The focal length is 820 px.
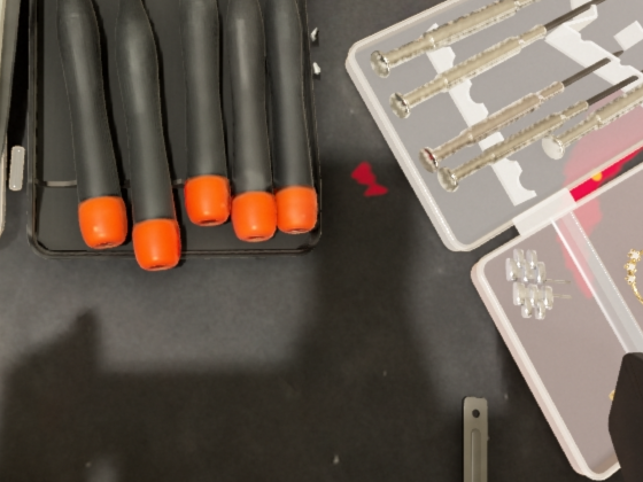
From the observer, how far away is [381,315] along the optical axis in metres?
0.221

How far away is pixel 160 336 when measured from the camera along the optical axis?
20.1cm

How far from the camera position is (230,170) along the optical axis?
0.214 metres

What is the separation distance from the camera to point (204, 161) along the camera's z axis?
0.200 meters

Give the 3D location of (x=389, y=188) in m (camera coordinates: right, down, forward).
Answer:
(0.019, -0.015, 0.230)

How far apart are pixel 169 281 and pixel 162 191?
0.024 metres

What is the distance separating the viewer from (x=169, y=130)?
0.211 m

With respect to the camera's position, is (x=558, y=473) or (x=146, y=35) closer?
(x=146, y=35)

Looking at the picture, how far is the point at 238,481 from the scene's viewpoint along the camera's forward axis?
7.86 inches

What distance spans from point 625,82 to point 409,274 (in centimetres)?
9.2

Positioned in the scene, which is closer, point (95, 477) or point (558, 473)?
point (95, 477)

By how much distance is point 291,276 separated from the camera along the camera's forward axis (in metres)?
0.215

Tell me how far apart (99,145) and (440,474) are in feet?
0.394

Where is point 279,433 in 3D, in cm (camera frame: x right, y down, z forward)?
(-1.1, 4.7, 20.6)

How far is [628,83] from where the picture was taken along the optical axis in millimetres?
253

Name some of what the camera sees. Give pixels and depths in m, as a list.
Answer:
- orange capped screwdriver (288, 123): 0.212 m

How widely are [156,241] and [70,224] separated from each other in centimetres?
2.4
